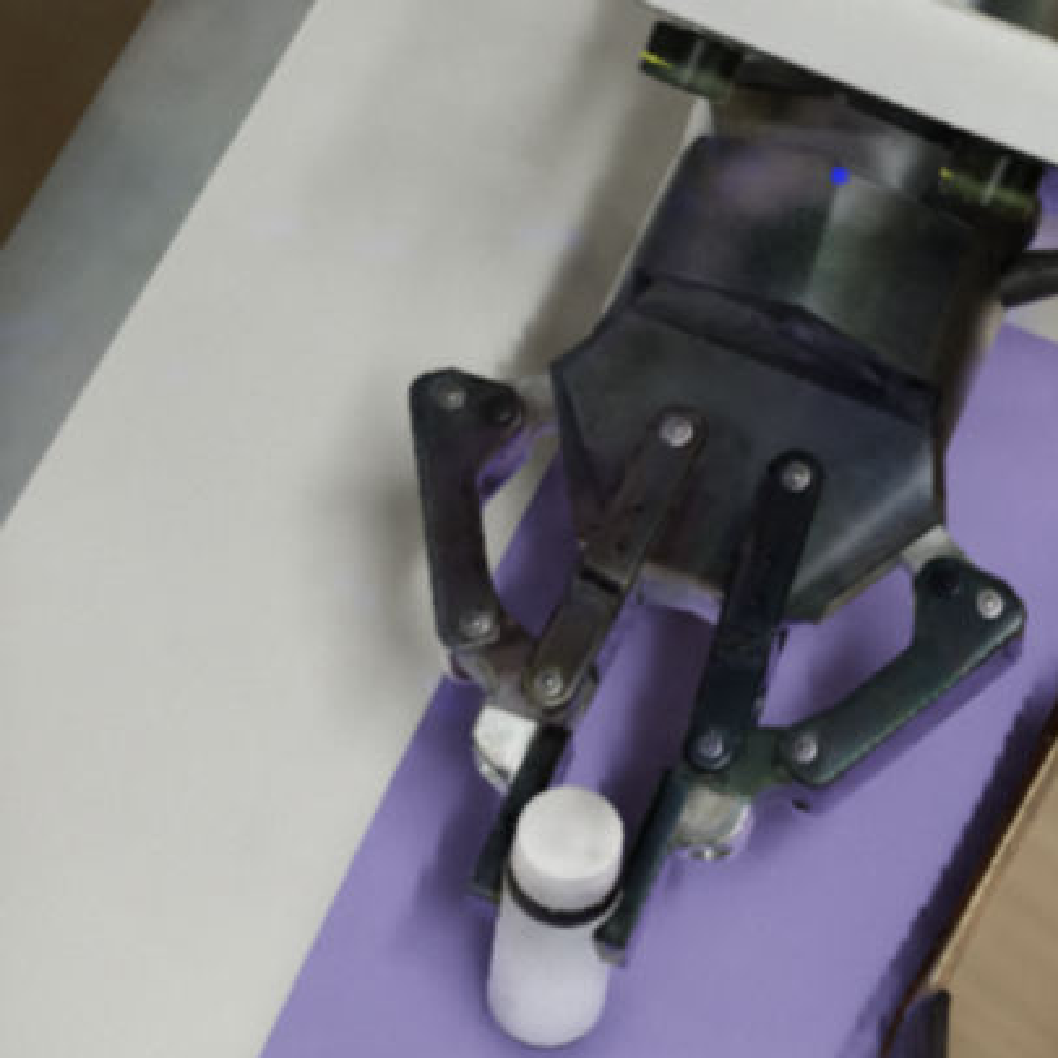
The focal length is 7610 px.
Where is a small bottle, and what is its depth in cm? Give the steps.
Pixel: (551, 983)
Edges: (495, 942), (599, 956)
Span in pixels = √((599 − 495)² + (956 − 942)²) = 105 px
Physical span ≈ 2.2 cm
Distance from the camera = focal length × physical span / span in pixels = 7610 × 2.2 / 105 = 159.4 cm
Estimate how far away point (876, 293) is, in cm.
152.0
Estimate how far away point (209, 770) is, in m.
1.579
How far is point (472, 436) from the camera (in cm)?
153.0
